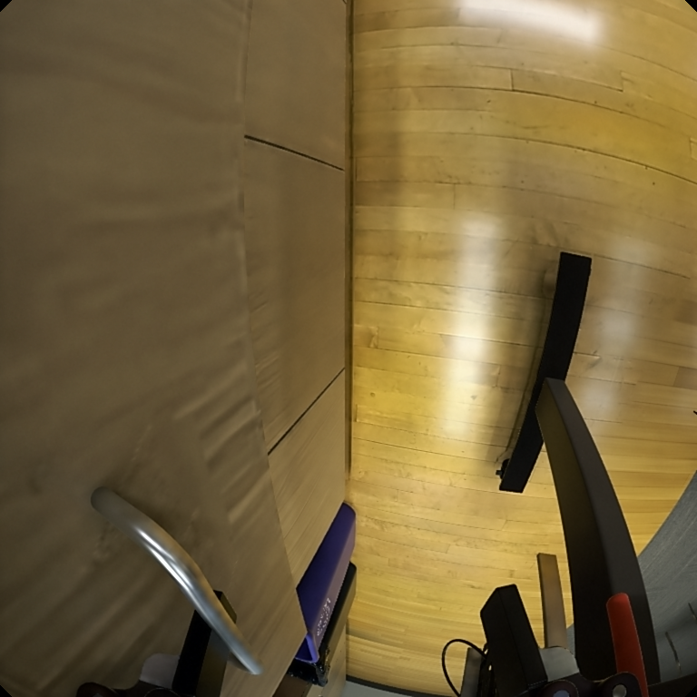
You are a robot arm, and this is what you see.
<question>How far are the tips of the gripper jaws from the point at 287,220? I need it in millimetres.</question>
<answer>444 mm</answer>
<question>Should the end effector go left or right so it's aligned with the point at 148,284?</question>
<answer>left</answer>
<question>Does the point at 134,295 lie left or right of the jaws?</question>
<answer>left</answer>
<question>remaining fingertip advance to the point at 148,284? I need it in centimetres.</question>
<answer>1.3 cm</answer>
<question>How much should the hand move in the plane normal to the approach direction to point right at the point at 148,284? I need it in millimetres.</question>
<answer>54 mm to the left, 97 mm up</answer>
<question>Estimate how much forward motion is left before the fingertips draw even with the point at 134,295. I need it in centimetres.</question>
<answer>0.8 cm</answer>
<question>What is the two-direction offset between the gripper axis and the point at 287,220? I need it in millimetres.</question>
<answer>91 mm to the left, 117 mm up</answer>
